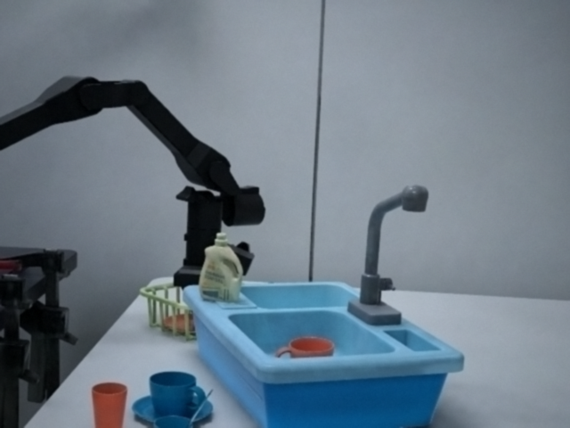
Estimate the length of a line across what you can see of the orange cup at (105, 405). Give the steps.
Real size ≈ 3.7 cm
Edge pixels: (92, 405), (125, 405)
Apparent size = 125 - 92 = 33 px
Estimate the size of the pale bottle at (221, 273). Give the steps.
Real size ≈ 7.8 cm
Edge pixels: (217, 301), (226, 246)
Apparent size = √((226 - 217)² + (301 - 246)²) = 56 px
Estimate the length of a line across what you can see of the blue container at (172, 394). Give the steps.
Real size ≈ 6.6 cm
Edge pixels: (150, 396), (203, 390)
Apparent size = √((203 - 150)² + (396 - 390)²) = 53 px
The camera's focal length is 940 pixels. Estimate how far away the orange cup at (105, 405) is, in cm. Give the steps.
Depth = focal length × real size / apparent size = 940 × 3.7 / 33 = 105.4 cm
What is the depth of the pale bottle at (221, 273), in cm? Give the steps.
Depth = focal length × real size / apparent size = 940 × 7.8 / 56 = 130.9 cm
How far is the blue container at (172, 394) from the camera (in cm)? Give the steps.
Depth = focal length × real size / apparent size = 940 × 6.6 / 53 = 117.1 cm
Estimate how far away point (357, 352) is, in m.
1.256
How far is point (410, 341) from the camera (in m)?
1.228
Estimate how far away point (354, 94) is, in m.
1.828
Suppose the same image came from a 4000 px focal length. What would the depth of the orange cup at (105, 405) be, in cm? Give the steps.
Depth = focal length × real size / apparent size = 4000 × 3.7 / 33 = 448.5 cm
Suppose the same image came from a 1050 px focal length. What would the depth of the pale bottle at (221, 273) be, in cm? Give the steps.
Depth = focal length × real size / apparent size = 1050 × 7.8 / 56 = 146.2 cm
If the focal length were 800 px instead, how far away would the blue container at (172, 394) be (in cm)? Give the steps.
Depth = focal length × real size / apparent size = 800 × 6.6 / 53 = 99.6 cm
